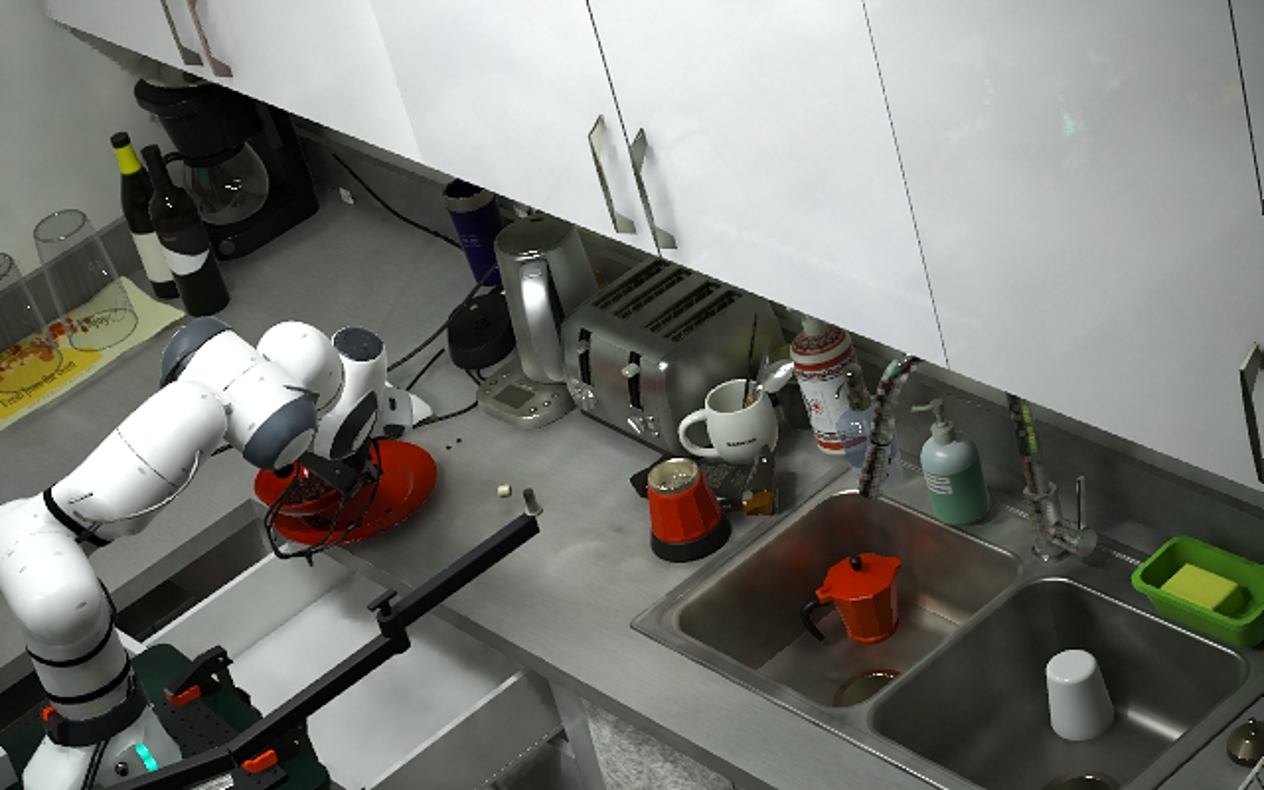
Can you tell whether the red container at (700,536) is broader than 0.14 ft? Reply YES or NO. YES.
